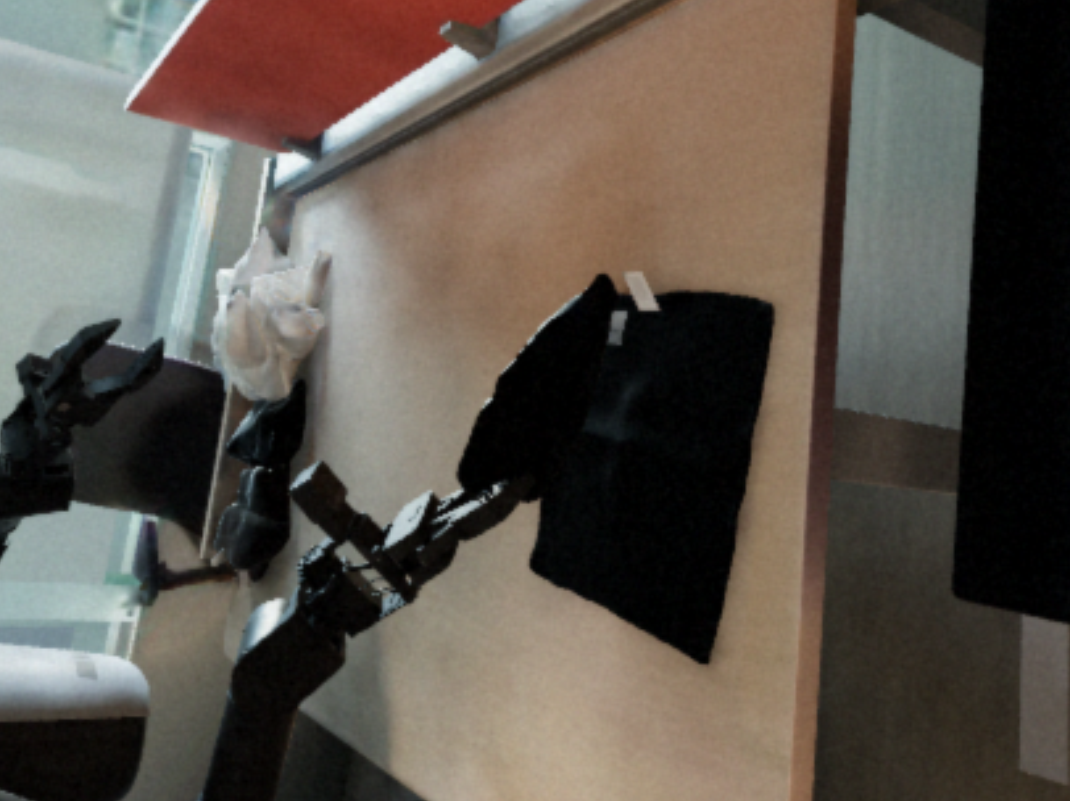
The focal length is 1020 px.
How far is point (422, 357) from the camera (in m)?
1.49
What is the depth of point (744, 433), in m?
0.89
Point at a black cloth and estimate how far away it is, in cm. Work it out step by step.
Position in the image: (538, 383)
Edges: (500, 481), (604, 274)
Size in pixels = √((604 - 500)² + (481 - 274)²) = 232 px
Real size ≈ 23.4 cm
Distance = focal length × real size / size in pixels = 1020 × 23.4 / 232 = 102.9 cm
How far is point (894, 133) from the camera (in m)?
1.80
